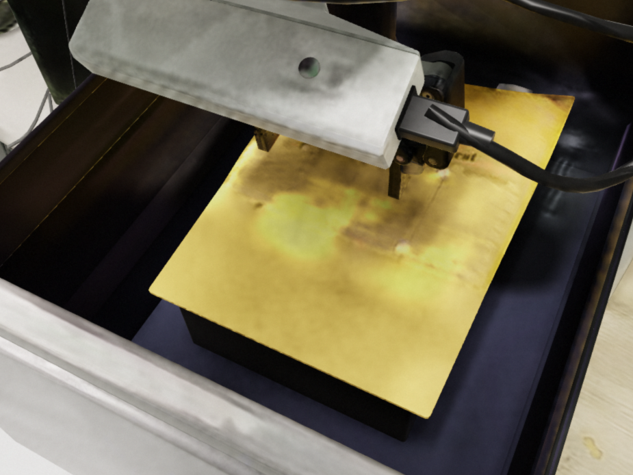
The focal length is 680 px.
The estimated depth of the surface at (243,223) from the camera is 491 mm.
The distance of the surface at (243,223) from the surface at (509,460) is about 238 mm.
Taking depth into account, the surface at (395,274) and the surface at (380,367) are 69 mm apart.
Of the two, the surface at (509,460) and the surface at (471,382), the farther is the surface at (471,382).
